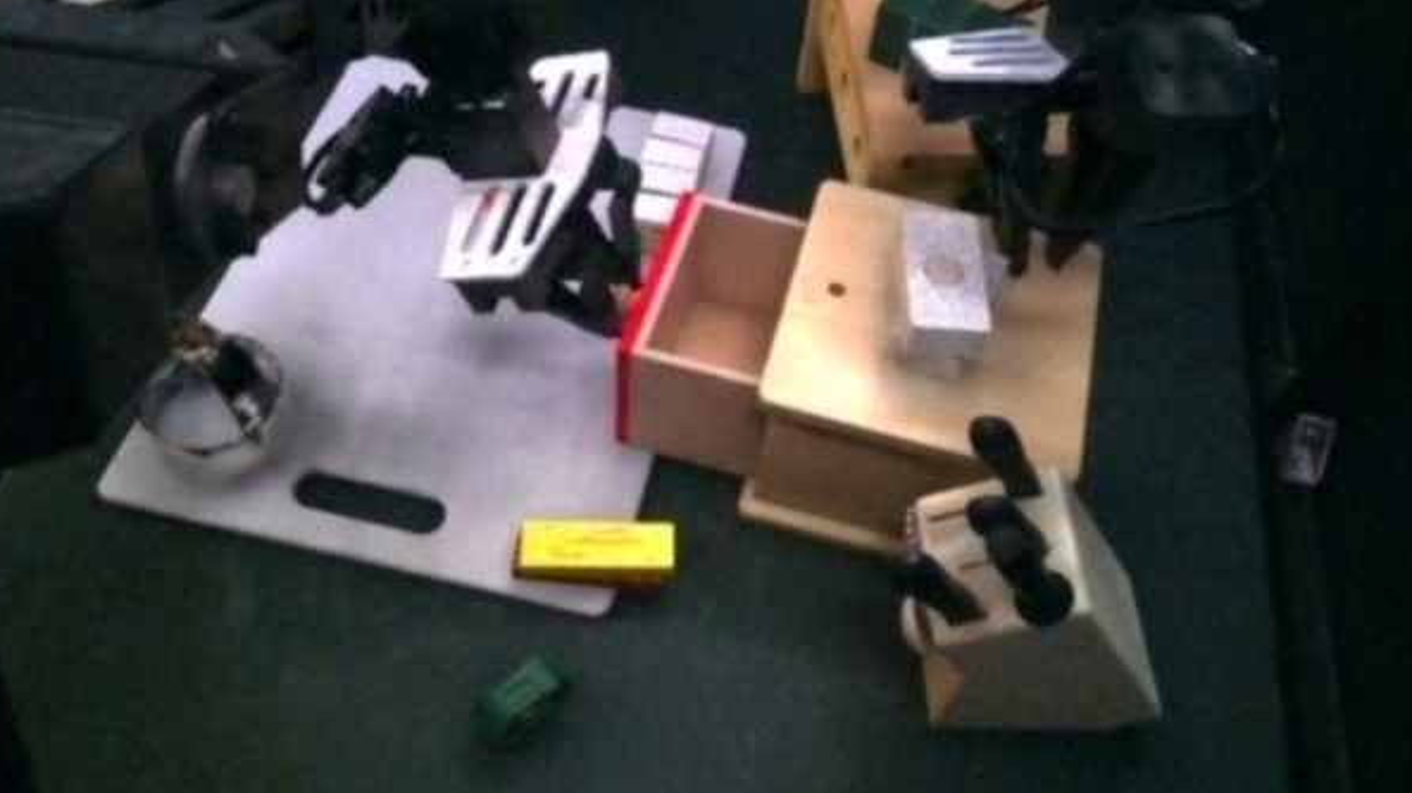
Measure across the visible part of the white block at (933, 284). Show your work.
True size ≈ 3.9 cm
Opposite edges: (898, 288), (985, 280)
Size in the image = √((985 - 898)² + (288 - 280)²) = 87 px
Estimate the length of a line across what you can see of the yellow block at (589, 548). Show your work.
True size ≈ 7.5 cm
Opposite edges: (522, 548), (673, 548)
Size in the image = 673 - 522 = 151 px
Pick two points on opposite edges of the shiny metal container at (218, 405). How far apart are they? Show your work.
True size ≈ 8.0 cm
Opposite edges: (188, 478), (248, 338)
Size in the image = √((248 - 188)² + (478 - 338)²) = 152 px
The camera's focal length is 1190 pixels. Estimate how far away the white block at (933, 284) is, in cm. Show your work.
Depth = focal length · true size / size in the image = 1190 · 3.9 / 87 = 53.3 cm
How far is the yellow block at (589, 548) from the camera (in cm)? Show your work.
Depth = focal length · true size / size in the image = 1190 · 7.5 / 151 = 59.1 cm
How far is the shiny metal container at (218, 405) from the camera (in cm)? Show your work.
Depth = focal length · true size / size in the image = 1190 · 8.0 / 152 = 62.6 cm
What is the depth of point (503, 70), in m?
0.51
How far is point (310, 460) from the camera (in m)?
0.63
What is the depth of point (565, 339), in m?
0.69
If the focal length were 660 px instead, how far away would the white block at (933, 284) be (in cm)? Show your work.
Depth = focal length · true size / size in the image = 660 · 3.9 / 87 = 29.6 cm
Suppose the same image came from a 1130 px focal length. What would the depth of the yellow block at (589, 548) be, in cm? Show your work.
Depth = focal length · true size / size in the image = 1130 · 7.5 / 151 = 56.1 cm
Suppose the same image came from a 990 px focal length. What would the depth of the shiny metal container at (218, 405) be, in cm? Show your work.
Depth = focal length · true size / size in the image = 990 · 8.0 / 152 = 52.1 cm
